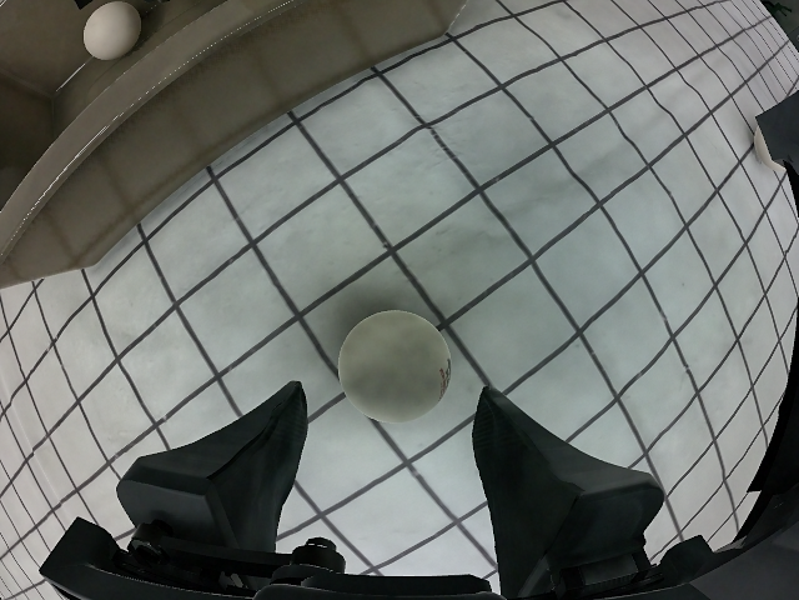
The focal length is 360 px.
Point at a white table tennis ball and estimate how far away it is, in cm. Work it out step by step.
Position in the image: (381, 350)
Edges: (354, 326), (434, 406)
Apparent span = sqrt((434 - 354)^2 + (406 - 326)^2) = 113 px
Real span ≈ 3.8 cm
Distance = focal length * real span / apparent span = 360 * 3.8 / 113 = 12.1 cm
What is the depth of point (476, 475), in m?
0.15
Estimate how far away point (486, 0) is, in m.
0.16
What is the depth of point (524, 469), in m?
0.08
